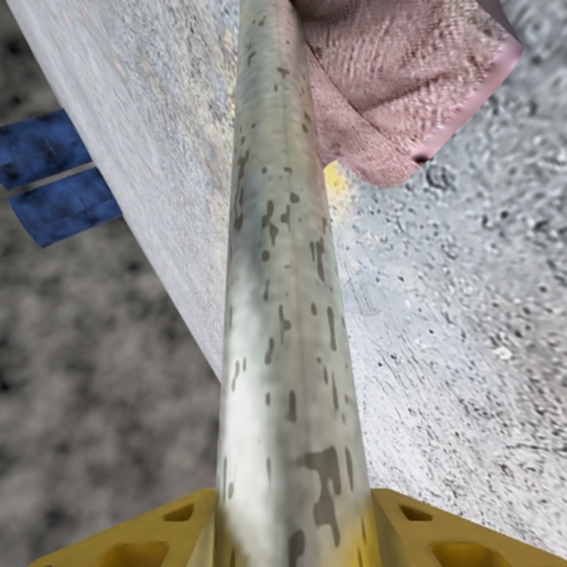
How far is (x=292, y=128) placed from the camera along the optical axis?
0.116 m

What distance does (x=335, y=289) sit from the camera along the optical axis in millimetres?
91

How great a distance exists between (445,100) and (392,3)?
0.047 metres

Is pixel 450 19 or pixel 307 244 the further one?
pixel 450 19

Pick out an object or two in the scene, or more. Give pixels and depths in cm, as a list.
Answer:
- pale speckled pipe (277,489): 6.2 cm

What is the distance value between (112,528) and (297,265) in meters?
0.066

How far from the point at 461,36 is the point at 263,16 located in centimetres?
8.6

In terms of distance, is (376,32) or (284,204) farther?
(376,32)

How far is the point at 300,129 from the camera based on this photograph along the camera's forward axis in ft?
0.387

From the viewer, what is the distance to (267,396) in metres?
0.071

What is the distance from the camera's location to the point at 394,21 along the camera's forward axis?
0.497 ft

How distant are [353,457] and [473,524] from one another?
0.081 feet

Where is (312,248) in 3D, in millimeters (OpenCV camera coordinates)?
(8, -9, 92)

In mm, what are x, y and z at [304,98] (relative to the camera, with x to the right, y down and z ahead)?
(8, -71, 131)

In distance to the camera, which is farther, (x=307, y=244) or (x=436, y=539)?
(x=307, y=244)

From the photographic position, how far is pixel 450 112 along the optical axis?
16.5cm

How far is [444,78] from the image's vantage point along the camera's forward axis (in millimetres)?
155

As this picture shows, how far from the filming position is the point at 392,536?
0.212 ft
